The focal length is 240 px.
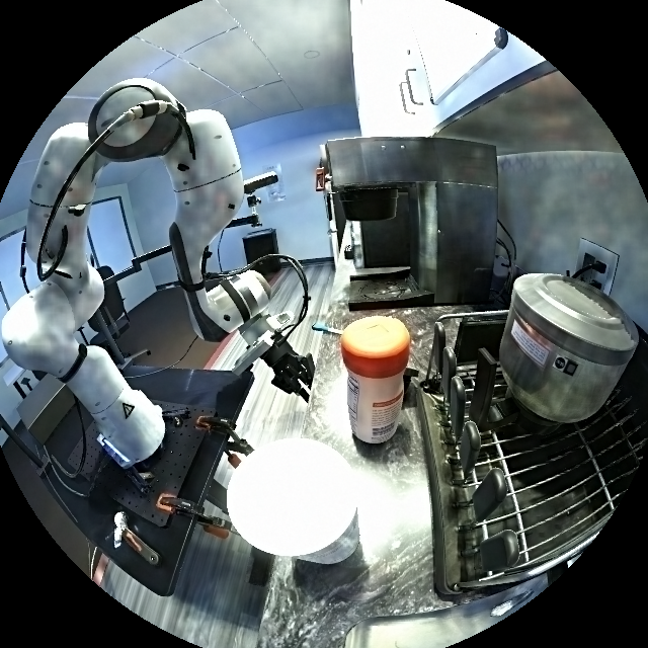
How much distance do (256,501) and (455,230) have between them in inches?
24.71

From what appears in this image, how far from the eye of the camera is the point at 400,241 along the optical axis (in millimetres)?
863

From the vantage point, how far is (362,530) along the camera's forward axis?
20.1 centimetres

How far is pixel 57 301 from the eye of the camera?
0.20 meters

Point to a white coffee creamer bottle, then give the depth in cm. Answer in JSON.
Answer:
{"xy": [384, 404], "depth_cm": 25.4}

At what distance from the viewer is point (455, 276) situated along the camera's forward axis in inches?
21.98

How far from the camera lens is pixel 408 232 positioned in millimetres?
839

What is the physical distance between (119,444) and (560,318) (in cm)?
67.4

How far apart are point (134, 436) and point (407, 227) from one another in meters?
1.05

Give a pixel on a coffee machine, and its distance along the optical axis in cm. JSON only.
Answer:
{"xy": [464, 211], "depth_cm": 46.6}

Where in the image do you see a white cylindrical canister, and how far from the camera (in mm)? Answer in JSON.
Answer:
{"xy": [281, 514], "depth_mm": 95}

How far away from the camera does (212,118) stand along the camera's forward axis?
0.671ft

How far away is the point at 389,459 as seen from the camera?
281 millimetres

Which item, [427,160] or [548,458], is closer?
[548,458]

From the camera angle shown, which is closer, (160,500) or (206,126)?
(206,126)

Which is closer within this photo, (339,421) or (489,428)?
(489,428)

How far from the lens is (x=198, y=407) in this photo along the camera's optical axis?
50.6 cm

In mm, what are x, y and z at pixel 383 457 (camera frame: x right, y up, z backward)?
(81, -183, -285)

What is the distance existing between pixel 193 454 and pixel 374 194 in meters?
0.71

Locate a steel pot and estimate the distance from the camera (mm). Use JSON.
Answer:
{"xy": [560, 356], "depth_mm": 126}

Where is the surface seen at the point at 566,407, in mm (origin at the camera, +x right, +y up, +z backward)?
(223, -77, -127)
